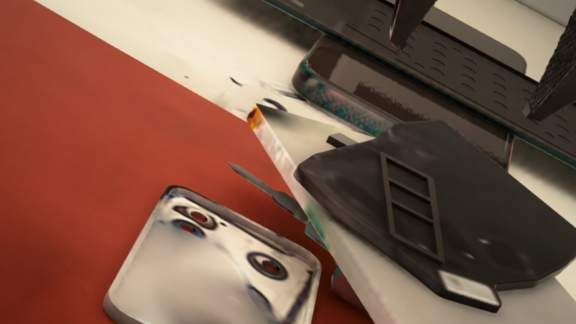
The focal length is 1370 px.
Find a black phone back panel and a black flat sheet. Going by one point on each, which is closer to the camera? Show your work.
Black phone back panel: at (569, 142), depth ≈ 47.1 cm
Black flat sheet: at (475, 239), depth ≈ 29.9 cm
Compare the depths: 29.9 < 47.1
Closer to the camera: black flat sheet
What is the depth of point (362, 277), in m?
0.27
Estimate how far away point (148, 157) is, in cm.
32.1
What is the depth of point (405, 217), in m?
0.29
